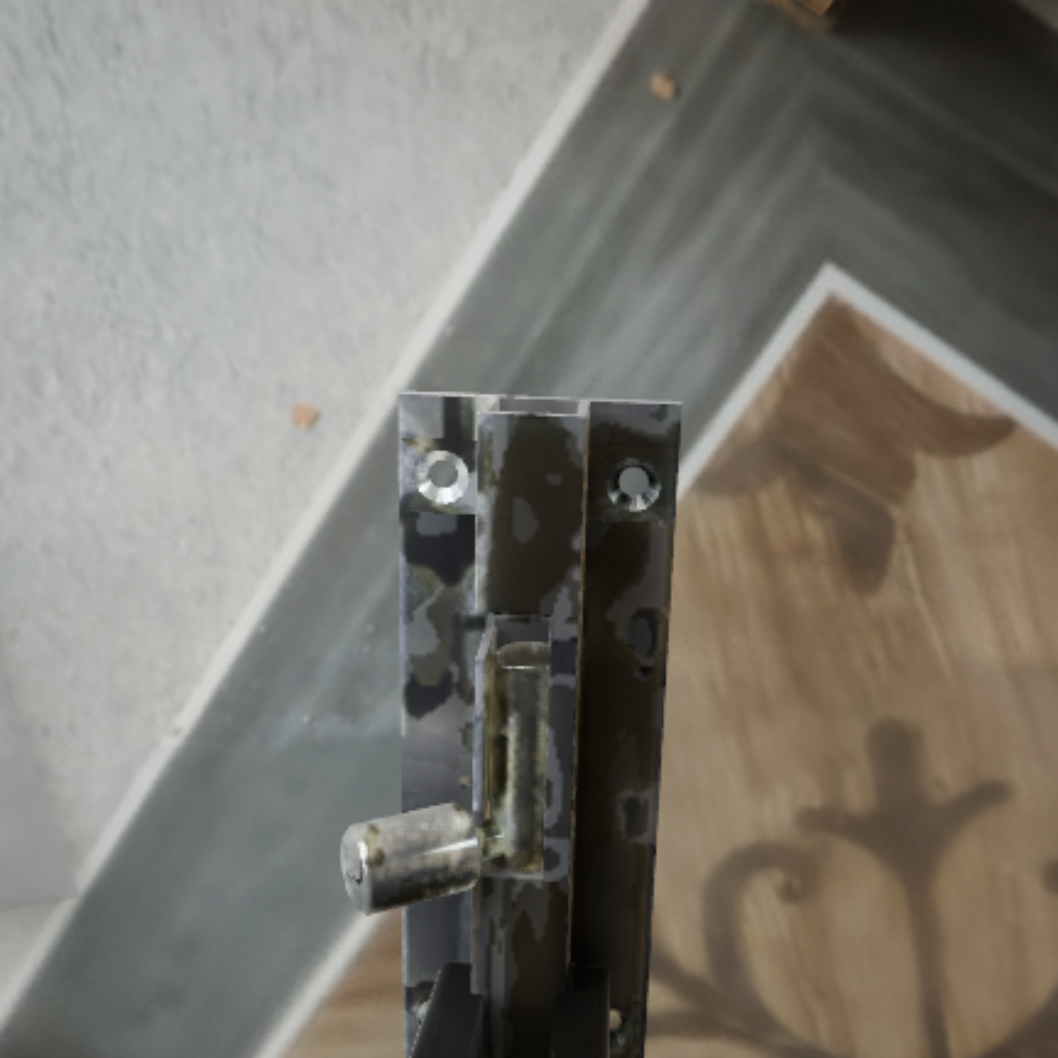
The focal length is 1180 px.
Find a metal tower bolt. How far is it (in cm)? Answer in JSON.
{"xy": [559, 748], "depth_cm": 13.7}
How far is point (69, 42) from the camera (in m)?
0.19
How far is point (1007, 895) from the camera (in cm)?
22.0
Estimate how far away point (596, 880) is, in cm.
15.3
